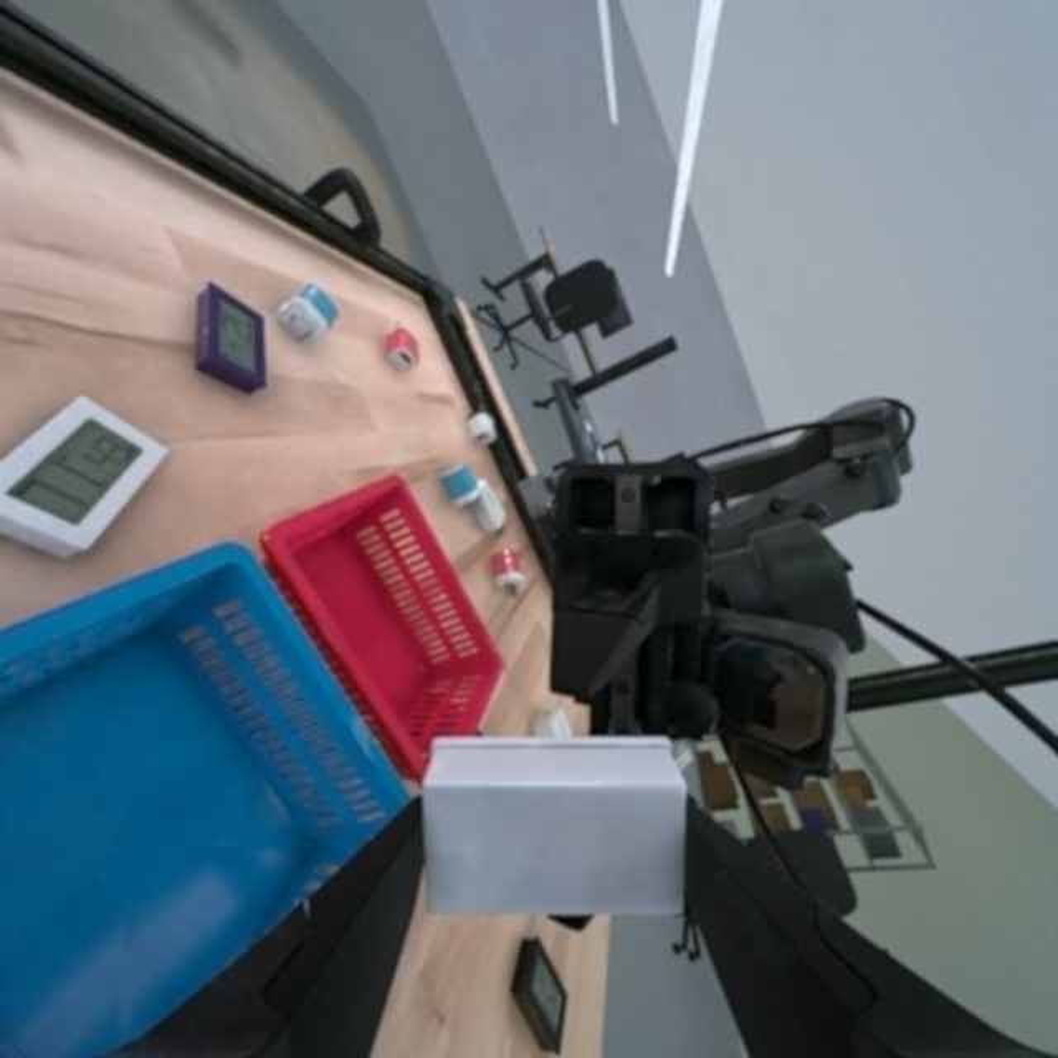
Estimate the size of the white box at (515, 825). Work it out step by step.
Physical size ~ 5.5 cm
Edge pixels: (423, 825), (683, 825)
Size in pixels = 683 - 423 = 260 px
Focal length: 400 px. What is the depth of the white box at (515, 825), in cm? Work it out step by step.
Depth = focal length * physical size / size in pixels = 400 * 5.5 / 260 = 8.5 cm
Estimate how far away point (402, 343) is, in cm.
39.9
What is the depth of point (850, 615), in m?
0.204
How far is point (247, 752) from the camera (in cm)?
18.0
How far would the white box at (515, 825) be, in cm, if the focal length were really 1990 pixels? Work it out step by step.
Depth = focal length * physical size / size in pixels = 1990 * 5.5 / 260 = 42.1 cm
